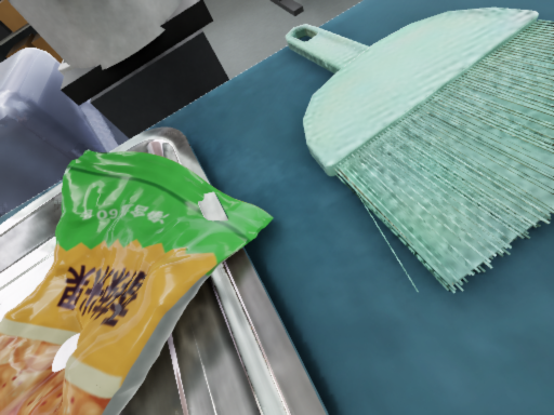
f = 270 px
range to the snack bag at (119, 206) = 13.0 centimetres
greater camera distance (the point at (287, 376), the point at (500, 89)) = The point at (500, 89)
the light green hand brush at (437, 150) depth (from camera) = 10.3 centimetres
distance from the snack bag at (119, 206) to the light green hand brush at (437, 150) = 14.2 centimetres
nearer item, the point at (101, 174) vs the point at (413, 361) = The point at (413, 361)
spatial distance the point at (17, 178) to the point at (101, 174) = 36.7 centimetres
